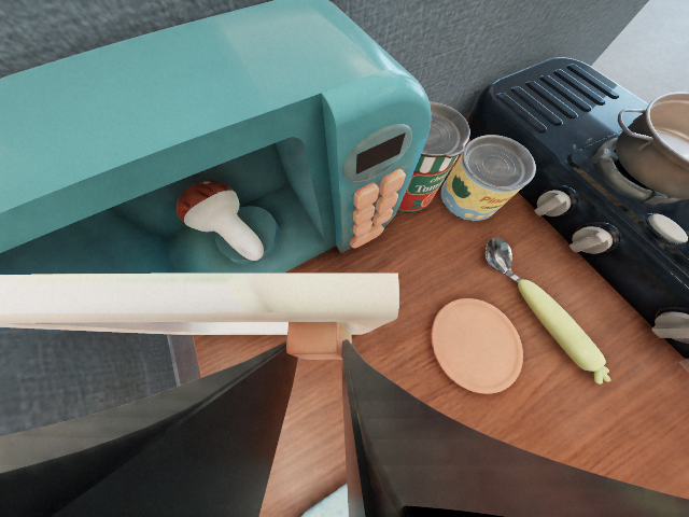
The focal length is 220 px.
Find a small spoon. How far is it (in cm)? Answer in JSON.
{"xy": [544, 310], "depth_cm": 19.7}
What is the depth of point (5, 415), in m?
0.138
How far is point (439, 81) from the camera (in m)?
0.246
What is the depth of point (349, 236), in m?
0.202
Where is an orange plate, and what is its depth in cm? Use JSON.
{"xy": [461, 345], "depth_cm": 19.5}
